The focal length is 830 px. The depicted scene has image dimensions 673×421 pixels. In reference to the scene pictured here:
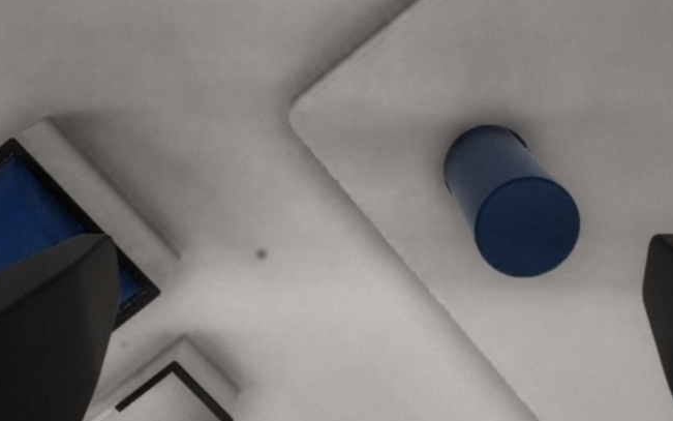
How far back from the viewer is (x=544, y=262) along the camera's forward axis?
0.407 feet

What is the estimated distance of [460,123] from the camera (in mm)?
154

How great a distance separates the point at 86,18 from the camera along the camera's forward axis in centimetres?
16.2

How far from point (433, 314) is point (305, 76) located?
59mm

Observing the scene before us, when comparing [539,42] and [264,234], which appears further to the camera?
[264,234]

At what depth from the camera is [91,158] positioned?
6.70 inches

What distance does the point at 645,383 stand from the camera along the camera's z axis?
170 mm

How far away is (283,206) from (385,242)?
2.3cm

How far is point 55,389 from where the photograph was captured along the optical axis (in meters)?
0.098

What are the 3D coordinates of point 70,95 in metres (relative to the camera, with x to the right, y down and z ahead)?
(-0.053, -0.023, 0.167)

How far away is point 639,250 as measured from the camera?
162mm

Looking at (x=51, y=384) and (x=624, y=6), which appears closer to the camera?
(x=51, y=384)

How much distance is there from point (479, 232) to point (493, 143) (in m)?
0.025

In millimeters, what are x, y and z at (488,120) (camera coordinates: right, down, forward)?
(29, -17, 154)

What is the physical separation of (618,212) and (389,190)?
0.148 feet

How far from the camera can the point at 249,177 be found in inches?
6.75

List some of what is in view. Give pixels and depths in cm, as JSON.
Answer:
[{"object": "blue peg", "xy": [502, 209], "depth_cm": 12.2}]

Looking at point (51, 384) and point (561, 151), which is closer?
point (51, 384)
